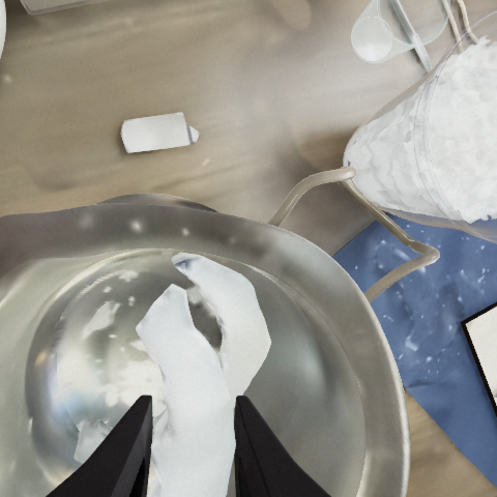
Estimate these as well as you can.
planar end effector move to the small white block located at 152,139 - left: 3cm and up: 6cm
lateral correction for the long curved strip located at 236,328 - right
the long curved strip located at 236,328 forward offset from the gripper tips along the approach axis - 3cm
